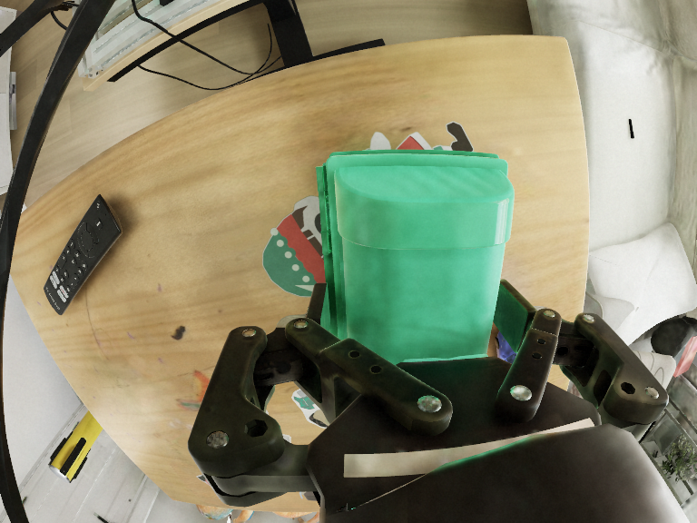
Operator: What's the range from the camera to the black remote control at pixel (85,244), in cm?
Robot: 19.3 centimeters.
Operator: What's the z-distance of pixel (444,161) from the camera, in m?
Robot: 0.118 meters.
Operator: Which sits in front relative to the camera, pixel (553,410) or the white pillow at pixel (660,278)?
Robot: Pixel (553,410).
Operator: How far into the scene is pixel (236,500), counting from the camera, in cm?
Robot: 6.4 centimeters.
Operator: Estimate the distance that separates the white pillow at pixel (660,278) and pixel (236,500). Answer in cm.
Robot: 126.9 centimeters.
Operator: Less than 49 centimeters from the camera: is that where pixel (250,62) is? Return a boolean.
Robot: False
